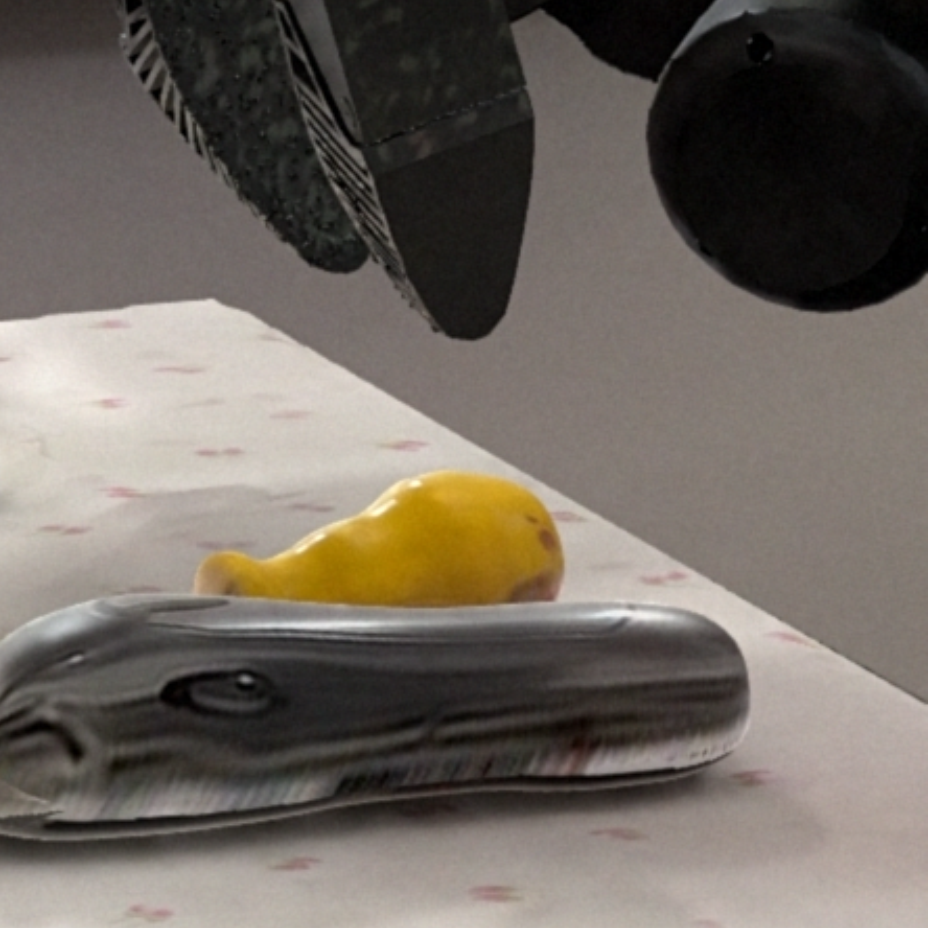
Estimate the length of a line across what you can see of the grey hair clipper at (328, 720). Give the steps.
Real size ≈ 3.2 cm
Edges: (318, 604), (336, 806)
Apparent size = √((336 − 318)² + (806 − 604)²) = 203 px
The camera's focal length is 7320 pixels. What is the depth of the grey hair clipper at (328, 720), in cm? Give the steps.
Distance from the camera = focal length × real size / apparent size = 7320 × 3.2 / 203 = 115.4 cm
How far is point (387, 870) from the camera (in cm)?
112.0
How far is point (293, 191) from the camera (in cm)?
120.5
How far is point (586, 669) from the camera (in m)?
1.144
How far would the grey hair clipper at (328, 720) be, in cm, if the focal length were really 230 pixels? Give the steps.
Distance from the camera = focal length × real size / apparent size = 230 × 3.2 / 203 = 3.6 cm
